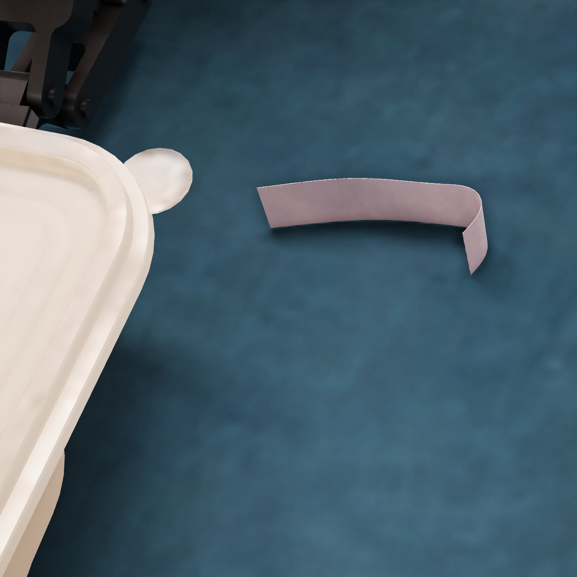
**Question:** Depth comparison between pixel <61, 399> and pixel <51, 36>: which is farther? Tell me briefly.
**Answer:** Pixel <51, 36>, by depth.

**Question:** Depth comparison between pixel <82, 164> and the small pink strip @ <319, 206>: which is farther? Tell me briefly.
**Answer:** The small pink strip @ <319, 206>, by depth.

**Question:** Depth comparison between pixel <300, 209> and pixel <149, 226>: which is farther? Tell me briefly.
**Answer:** Pixel <300, 209>, by depth.

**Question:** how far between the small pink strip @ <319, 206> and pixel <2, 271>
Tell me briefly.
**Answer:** Roughly 0.099 meters.

